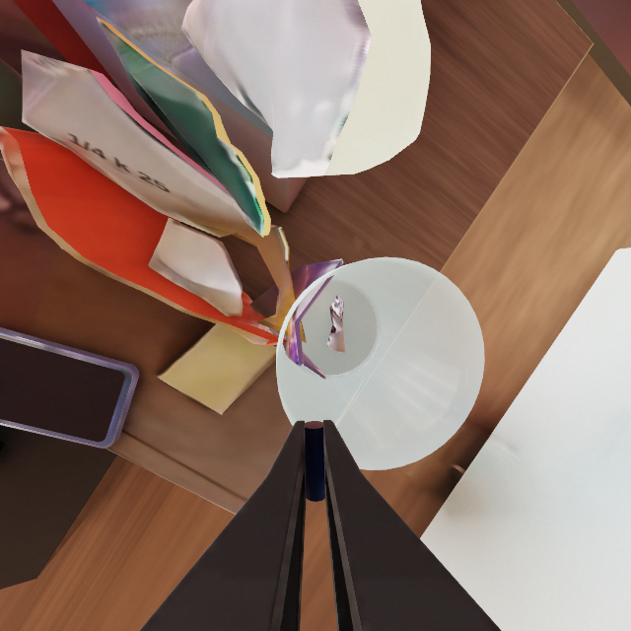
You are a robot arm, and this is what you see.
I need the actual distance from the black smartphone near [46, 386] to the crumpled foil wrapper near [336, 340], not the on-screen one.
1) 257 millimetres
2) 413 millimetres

1)

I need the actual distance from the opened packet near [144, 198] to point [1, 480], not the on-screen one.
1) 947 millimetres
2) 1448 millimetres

1)

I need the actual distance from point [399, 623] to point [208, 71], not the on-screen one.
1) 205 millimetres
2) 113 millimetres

1)

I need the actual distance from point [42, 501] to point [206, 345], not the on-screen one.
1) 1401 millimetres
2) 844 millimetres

2)

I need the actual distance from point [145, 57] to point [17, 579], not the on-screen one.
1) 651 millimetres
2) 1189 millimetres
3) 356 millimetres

2)

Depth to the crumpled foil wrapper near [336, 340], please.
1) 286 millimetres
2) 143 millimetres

1)

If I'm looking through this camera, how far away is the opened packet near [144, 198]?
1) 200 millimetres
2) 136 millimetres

1)

